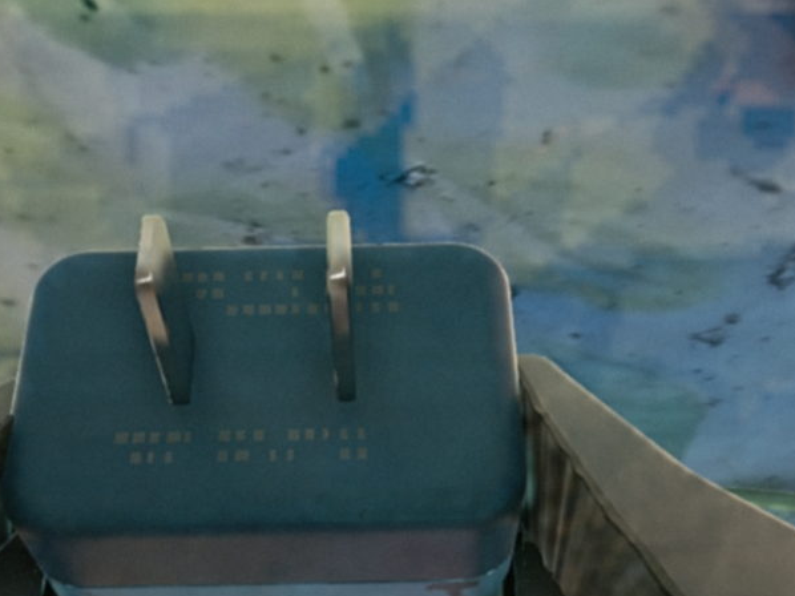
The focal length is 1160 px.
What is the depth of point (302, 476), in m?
0.085
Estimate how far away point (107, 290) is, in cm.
9.5
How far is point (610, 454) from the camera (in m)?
0.077
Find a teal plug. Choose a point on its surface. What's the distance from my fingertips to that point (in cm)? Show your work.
Where the fingertips would meet: pixel (286, 425), depth ≈ 11.1 cm
Teal plug: pixel (246, 462), depth ≈ 8.6 cm
Ahead = object depth − fingertip depth = 8.6 − 11.1 = -2.5 cm
Right of the fingertips ≈ -0.1 cm
Down from the fingertips ≈ 0.2 cm
Straight-line distance = √(ahead² + right² + down²) = √((-2.5)² + (-0.1)² + 0.2²) = 2.5 cm
